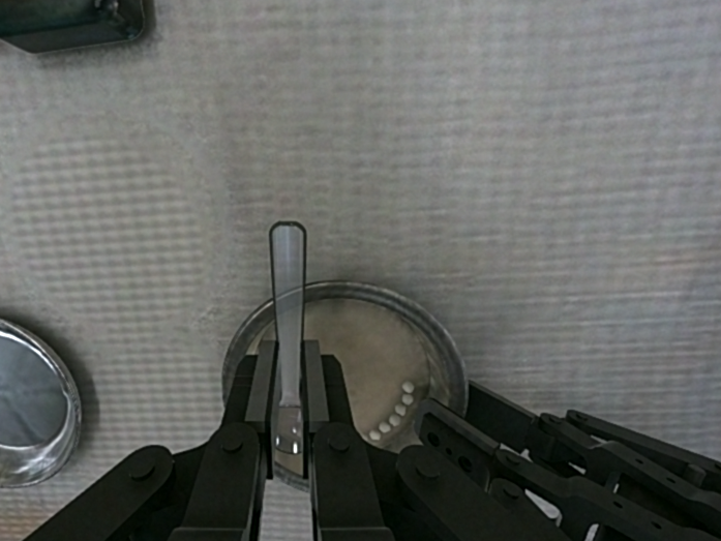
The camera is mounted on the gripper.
Question: So is the spot at pixel (390, 434) further from the camera than 10 cm, would you say? (yes/no)
Answer: yes

Question: Of the spot at pixel (215, 433) and the spot at pixel (47, 52), which is a longer way from the camera?
Answer: the spot at pixel (47, 52)

Question: Work out how far the spot at pixel (329, 408) is from the camera's viewpoint.
Answer: 8.9 cm

Question: What margin of depth does the spot at pixel (41, 378) have over the spot at pixel (337, 423)?
Answer: 10.2 cm

Question: From the camera, how far is the spot at pixel (458, 475)?
Answer: 7.3 cm

